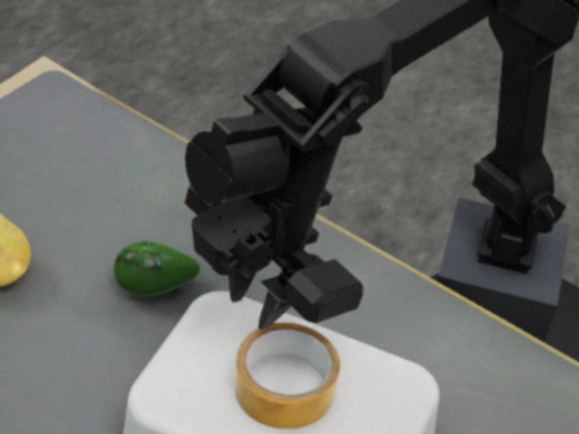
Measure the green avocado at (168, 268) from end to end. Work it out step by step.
Physical span ≈ 9.1 cm
Edges: (113, 268), (199, 268)
Span in the image = 199 − 113 = 86 px
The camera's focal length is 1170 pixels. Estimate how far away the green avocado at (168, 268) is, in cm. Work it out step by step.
Depth = focal length × physical span ÷ span in the image = 1170 × 9.1 ÷ 86 = 123.8 cm
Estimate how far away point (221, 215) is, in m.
0.981
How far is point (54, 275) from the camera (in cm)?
127.8
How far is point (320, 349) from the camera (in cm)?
109.0
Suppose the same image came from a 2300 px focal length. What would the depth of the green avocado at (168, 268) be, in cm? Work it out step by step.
Depth = focal length × physical span ÷ span in the image = 2300 × 9.1 ÷ 86 = 243.4 cm
